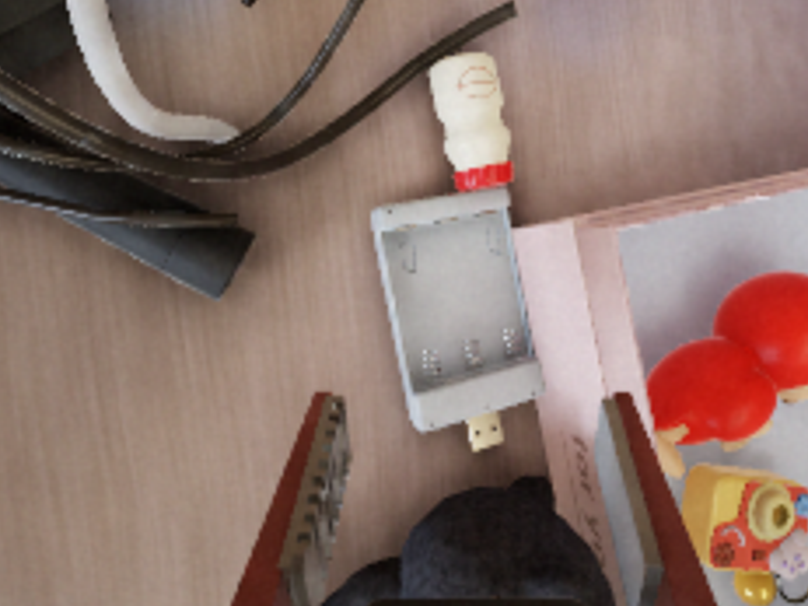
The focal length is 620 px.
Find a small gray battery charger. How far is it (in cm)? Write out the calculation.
Position in the image: (445, 274)
Endpoints: (437, 196), (486, 447)
Apparent span = sqrt((486 - 437)**2 + (447 - 196)**2) = 256 px
Real span ~ 8.9 cm
Depth = focal length * real span / apparent span = 620 * 8.9 / 256 = 21.6 cm
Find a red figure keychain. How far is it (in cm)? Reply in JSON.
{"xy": [802, 338], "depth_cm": 21.3}
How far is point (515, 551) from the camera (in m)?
0.170
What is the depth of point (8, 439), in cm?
17.5
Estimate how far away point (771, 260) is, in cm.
26.9
